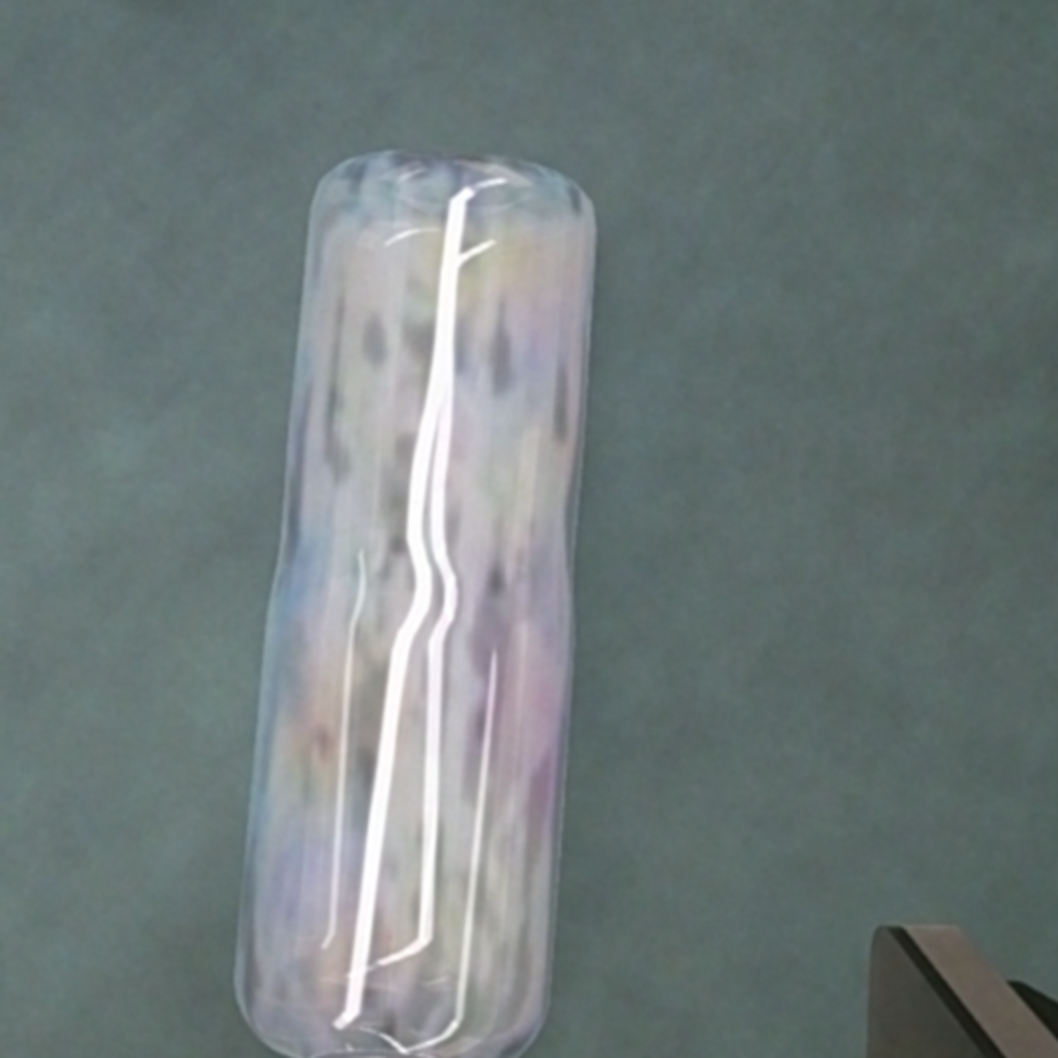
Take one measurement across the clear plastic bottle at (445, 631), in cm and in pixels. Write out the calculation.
True span ≈ 5.5 cm
Edges: (267, 616), (574, 642)
Apparent span = √((574 − 267)² + (642 − 616)²) = 308 px
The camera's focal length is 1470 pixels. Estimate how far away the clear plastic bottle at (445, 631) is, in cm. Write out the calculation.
Depth = focal length × true span / apparent span = 1470 × 5.5 / 308 = 26.2 cm
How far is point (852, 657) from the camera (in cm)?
30.4
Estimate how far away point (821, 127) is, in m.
0.314
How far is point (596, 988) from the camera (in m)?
0.296
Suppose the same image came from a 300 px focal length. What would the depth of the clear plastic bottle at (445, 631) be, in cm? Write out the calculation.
Depth = focal length × true span / apparent span = 300 × 5.5 / 308 = 5.4 cm
